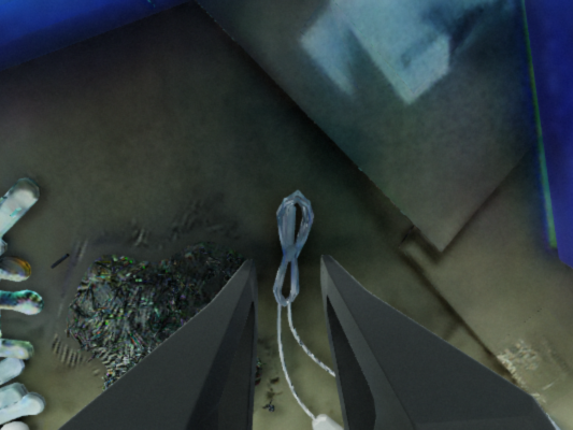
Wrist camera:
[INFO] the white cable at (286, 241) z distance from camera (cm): 13.7
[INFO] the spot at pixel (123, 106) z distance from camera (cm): 12.7
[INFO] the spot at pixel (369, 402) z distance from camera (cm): 8.9
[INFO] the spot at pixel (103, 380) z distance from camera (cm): 15.9
